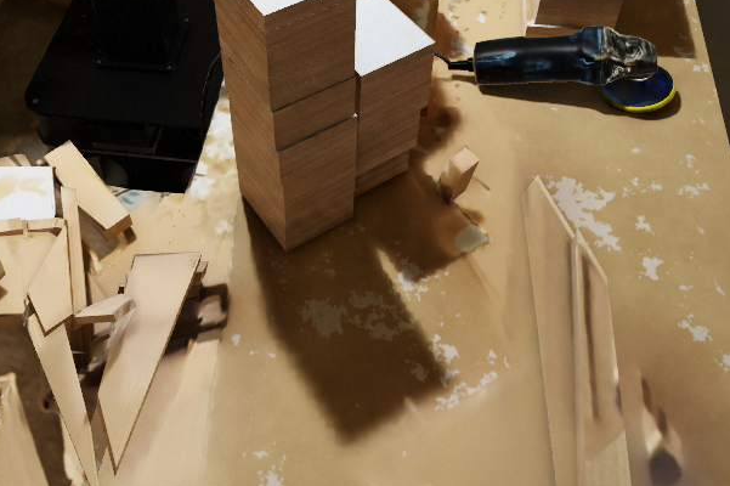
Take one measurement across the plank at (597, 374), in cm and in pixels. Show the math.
Real span ≈ 4.6 cm
Endpoints: (574, 375), (618, 374)
Apparent span = √((618 − 574)² + (375 − 374)²) = 44 px
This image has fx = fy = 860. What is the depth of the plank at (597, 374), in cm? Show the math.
Distance from the camera = focal length × real span / apparent span = 860 × 4.6 / 44 = 89.9 cm
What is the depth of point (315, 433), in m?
0.94
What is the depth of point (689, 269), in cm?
106.2
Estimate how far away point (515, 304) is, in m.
1.04
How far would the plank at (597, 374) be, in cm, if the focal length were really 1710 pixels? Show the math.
Distance from the camera = focal length × real span / apparent span = 1710 × 4.6 / 44 = 178.8 cm
